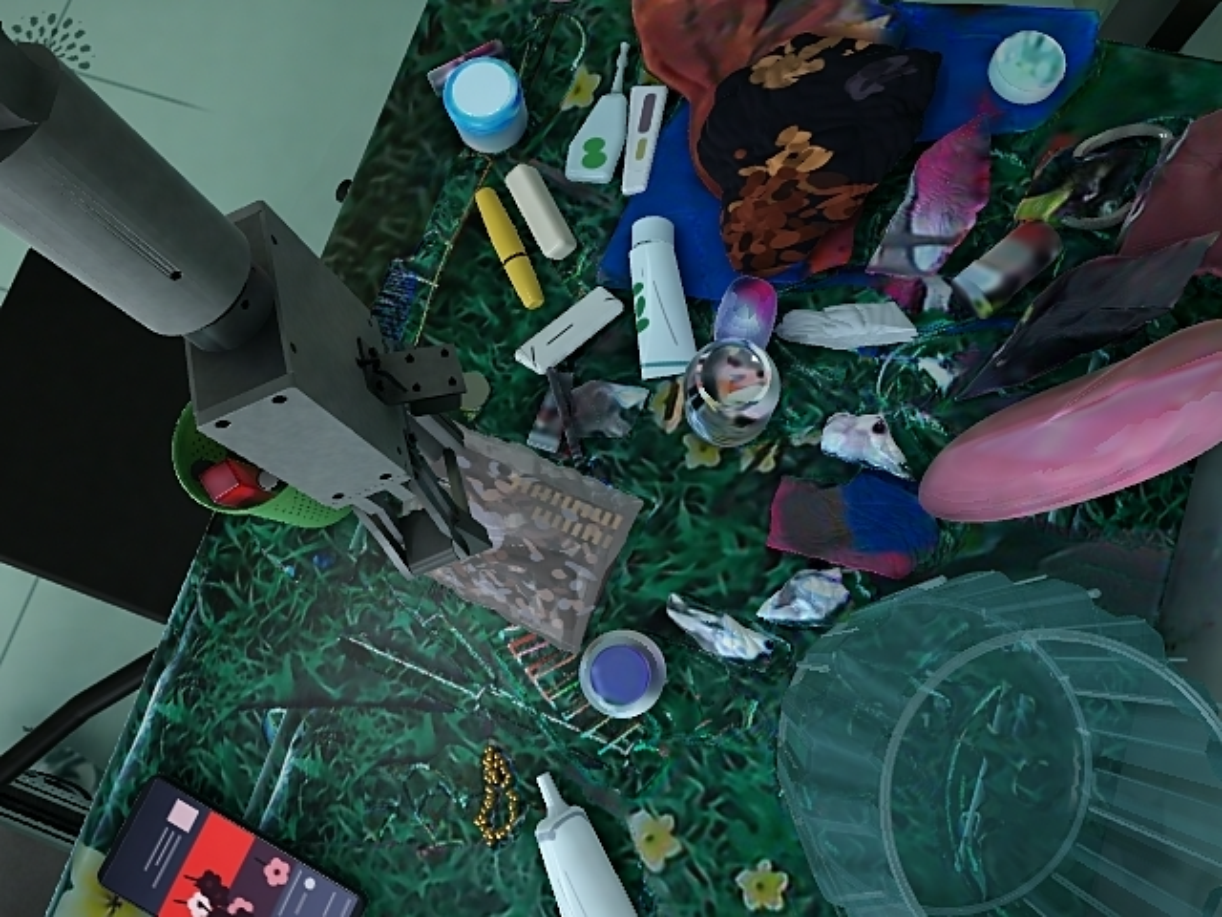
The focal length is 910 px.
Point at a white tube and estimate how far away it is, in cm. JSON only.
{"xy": [571, 875], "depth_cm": 53.0}
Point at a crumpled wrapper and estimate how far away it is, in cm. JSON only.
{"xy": [831, 600], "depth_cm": 56.5}
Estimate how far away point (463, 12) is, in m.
0.682
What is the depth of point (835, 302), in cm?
61.5
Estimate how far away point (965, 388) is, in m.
0.597
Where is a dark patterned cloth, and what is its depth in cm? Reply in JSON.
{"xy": [791, 106], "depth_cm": 60.2}
